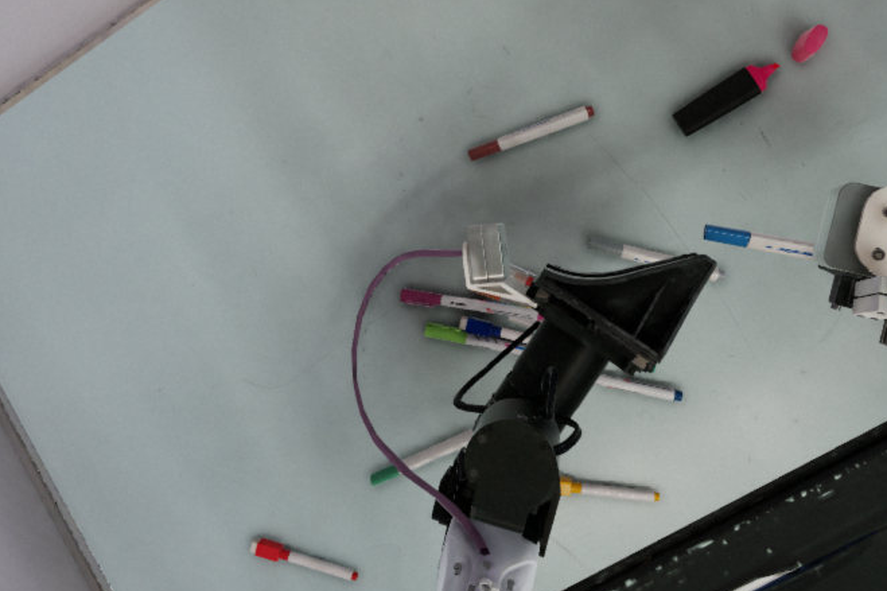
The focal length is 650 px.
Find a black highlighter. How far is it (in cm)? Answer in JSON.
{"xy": [688, 121], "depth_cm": 58.6}
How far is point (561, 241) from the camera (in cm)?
61.6
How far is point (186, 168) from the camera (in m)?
0.667
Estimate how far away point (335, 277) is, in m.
0.647
